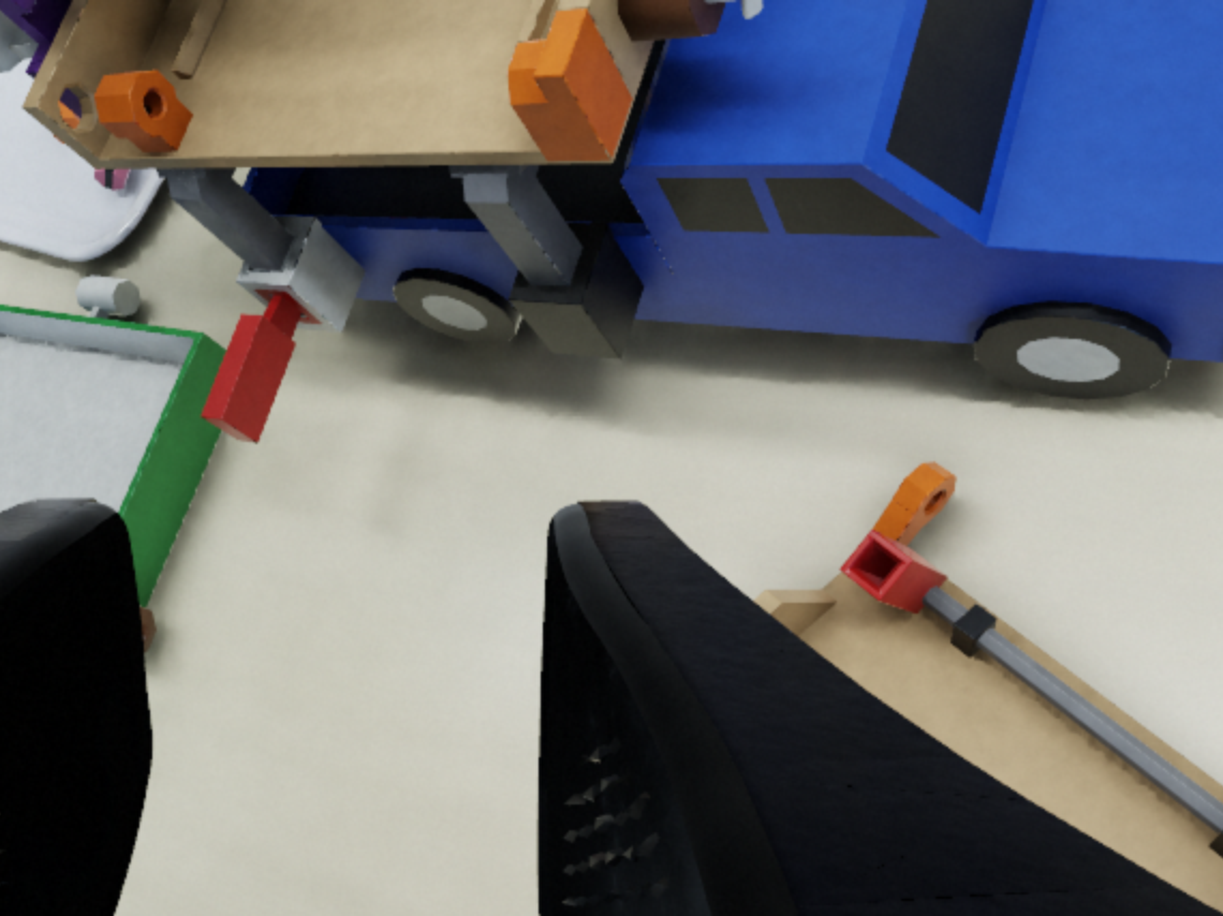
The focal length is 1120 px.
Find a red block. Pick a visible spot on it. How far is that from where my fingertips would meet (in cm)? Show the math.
Where the fingertips would meet: at (340, 617), depth: about 7.3 cm
Red block: at (252, 365), depth: about 33.8 cm
Ahead = object depth - fingertip depth = 33.8 - 7.3 = 26.5 cm
Right of the fingertips: about -5.9 cm
Down from the fingertips: about -5.2 cm
Total distance = sqrt(ahead^2 + right^2 + down^2) = sqrt(26.5^2 + (-5.9)^2 + (-5.2)^2) = 27.6 cm
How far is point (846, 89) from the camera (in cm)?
23.9
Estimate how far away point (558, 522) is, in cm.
6.6
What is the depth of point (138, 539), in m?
0.40
